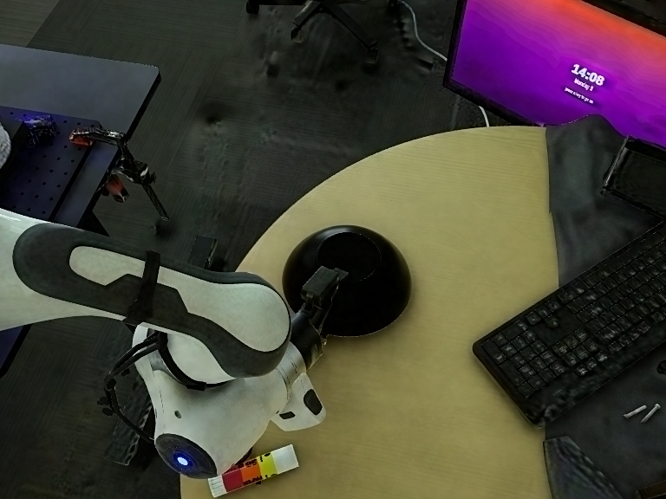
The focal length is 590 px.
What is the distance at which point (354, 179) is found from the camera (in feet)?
3.34

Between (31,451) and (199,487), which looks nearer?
(199,487)

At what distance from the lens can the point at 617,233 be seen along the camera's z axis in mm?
933

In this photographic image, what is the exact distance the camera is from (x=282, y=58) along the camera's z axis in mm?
2208

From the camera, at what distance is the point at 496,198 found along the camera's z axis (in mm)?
989

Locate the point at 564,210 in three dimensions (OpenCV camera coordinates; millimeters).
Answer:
(380, -63, 960)

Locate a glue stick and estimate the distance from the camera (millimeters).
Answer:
(258, 463), 756 millimeters

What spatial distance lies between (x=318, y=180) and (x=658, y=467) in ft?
4.42

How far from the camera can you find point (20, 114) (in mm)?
1007

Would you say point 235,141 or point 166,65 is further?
point 166,65

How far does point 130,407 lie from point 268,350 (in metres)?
1.02

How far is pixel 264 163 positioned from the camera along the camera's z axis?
1959 millimetres

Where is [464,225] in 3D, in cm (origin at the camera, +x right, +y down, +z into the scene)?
(21.6, -3.9, 96.4)

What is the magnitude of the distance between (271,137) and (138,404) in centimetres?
99.8

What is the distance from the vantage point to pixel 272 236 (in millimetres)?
963

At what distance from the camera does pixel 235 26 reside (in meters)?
2.31

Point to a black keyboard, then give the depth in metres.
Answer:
(607, 296), 0.865 metres

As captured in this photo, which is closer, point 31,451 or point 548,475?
point 548,475

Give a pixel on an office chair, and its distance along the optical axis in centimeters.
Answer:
(355, 31), 212.9 centimeters

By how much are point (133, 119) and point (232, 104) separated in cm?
113.2
